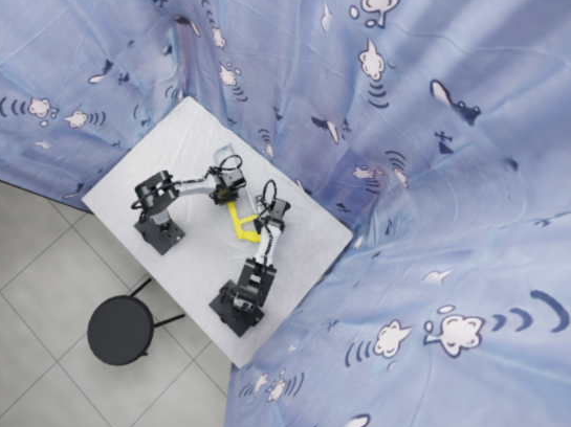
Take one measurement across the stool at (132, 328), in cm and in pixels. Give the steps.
Actual size ≈ 31.6 cm
Edge pixels: (106, 299), (149, 346)
Size in pixels = √((149 - 106)² + (346 - 299)²) = 64 px
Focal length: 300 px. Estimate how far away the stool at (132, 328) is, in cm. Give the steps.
Distance = focal length · actual size / size in pixels = 300 · 31.6 / 64 = 148.1 cm
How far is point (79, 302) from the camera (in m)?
1.928
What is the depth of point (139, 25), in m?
0.968
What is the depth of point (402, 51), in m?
0.531
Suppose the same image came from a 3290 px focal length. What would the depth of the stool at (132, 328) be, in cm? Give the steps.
Distance = focal length · actual size / size in pixels = 3290 · 31.6 / 64 = 1624.4 cm
